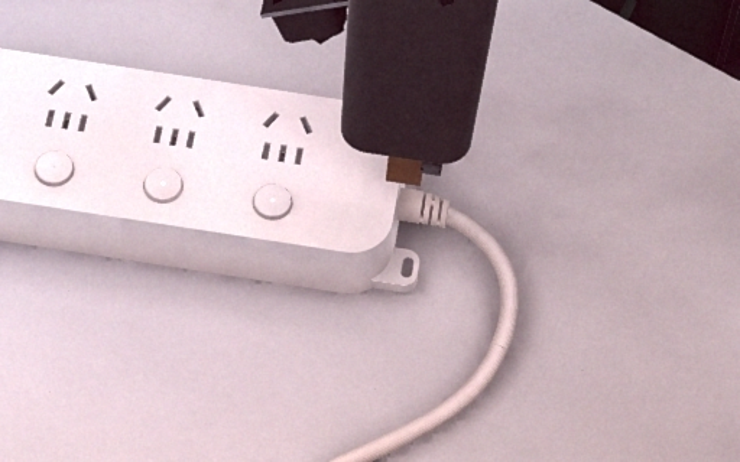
> The white power cord at [512, 302] is how far from the camera? Answer in m.
1.061 meters
> Give the depth of the surface at [724, 461] relative to the camera. Answer in m.
1.048 meters
> Range to the surface at [336, 319]? Answer in m.
1.071 meters
> Depth estimate for the surface at [74, 0], please. Answer in m.
1.139 meters
> camera to the surface at [466, 329] distance pls
Answer in m.
1.071 meters
> How far apart are the surface at [643, 315] and the white power cord at [512, 302] in real space, point to point? Answer in m.
0.054 meters
